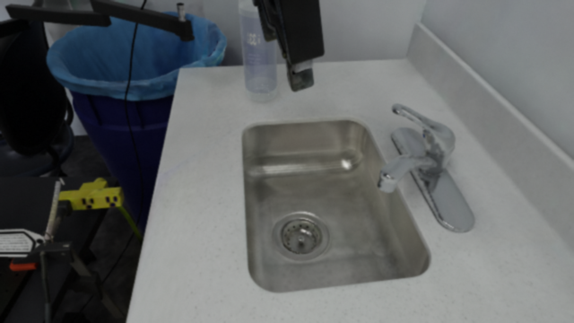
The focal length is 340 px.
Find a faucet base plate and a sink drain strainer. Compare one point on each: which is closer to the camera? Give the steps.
Faucet base plate: at (438, 187), depth: about 55.7 cm
Sink drain strainer: at (301, 242), depth: about 69.6 cm
Comparison: 55.7 < 69.6
Answer: faucet base plate
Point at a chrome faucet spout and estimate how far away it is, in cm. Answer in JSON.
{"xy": [400, 170], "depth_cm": 40.2}
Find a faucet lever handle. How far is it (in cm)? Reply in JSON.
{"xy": [442, 147], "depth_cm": 53.2}
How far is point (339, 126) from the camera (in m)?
0.765
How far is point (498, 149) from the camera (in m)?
0.616
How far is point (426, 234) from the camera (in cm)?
51.0
